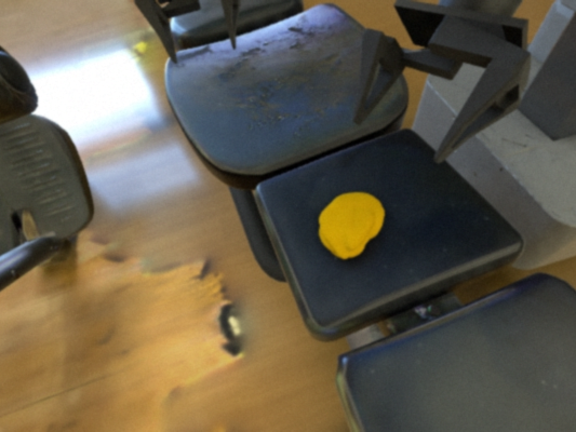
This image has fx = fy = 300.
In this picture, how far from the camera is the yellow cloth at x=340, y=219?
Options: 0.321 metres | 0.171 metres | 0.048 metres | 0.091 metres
0.321 metres
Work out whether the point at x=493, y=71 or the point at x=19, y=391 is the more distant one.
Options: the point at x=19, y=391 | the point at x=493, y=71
the point at x=19, y=391
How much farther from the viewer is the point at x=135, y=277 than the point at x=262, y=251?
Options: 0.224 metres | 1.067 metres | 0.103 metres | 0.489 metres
0.224 metres
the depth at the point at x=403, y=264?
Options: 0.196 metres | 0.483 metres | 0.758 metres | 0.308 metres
0.308 metres
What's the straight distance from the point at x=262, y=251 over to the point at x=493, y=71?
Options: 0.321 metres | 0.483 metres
0.483 metres
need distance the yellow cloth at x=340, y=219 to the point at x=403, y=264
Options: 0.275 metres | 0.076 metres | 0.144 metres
0.076 metres
